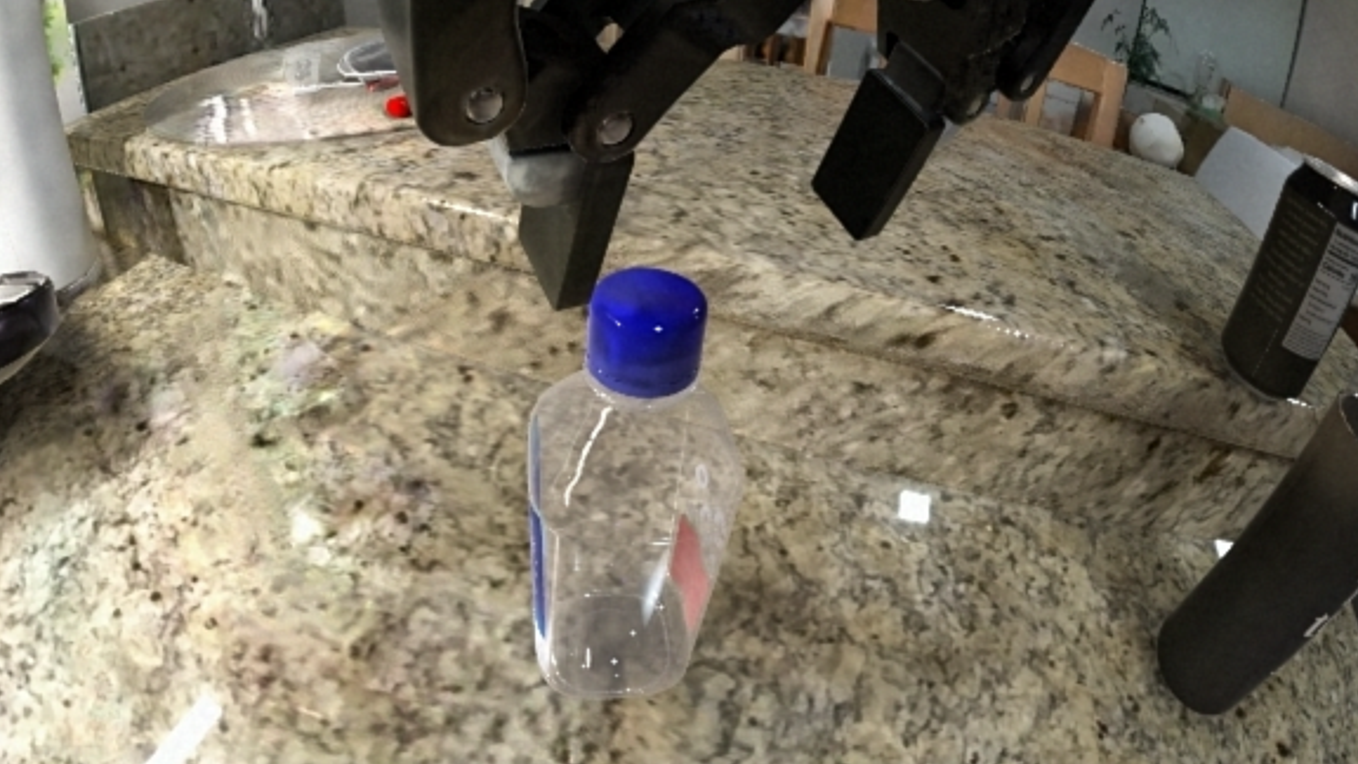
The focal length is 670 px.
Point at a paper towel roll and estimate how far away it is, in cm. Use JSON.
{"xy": [20, 149], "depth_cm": 38.8}
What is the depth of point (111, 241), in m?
0.562
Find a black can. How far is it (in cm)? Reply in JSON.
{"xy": [1262, 338], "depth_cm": 21.6}
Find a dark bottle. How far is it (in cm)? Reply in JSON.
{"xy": [1264, 595], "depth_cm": 16.0}
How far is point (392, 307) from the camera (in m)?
0.438
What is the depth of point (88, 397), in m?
0.371
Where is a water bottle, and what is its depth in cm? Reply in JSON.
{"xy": [630, 590], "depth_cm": 18.7}
